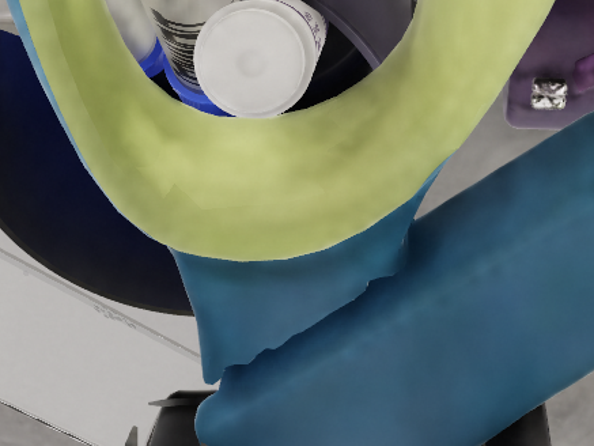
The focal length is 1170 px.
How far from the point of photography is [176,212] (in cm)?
8.2

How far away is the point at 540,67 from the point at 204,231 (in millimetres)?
229

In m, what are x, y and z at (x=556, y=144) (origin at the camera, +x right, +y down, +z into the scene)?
(0.020, -0.006, 0.088)

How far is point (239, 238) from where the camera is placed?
0.273 ft

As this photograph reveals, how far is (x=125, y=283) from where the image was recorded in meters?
0.242

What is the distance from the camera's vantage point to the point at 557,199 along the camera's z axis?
84 millimetres

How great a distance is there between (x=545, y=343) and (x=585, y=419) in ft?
1.162

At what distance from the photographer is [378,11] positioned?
0.685ft

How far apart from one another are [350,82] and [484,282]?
19.3cm

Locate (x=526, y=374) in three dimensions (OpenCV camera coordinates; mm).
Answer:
(19, 12, 95)

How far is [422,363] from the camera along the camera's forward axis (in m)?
0.094

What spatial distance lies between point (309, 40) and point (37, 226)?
112mm

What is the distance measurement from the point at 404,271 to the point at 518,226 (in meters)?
0.011

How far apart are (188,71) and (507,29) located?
0.144m

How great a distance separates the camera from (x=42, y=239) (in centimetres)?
23.6

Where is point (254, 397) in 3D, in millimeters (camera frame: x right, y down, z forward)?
(-3, 14, 99)

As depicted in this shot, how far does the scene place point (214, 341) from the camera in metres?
0.097

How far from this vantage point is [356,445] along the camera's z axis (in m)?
0.102
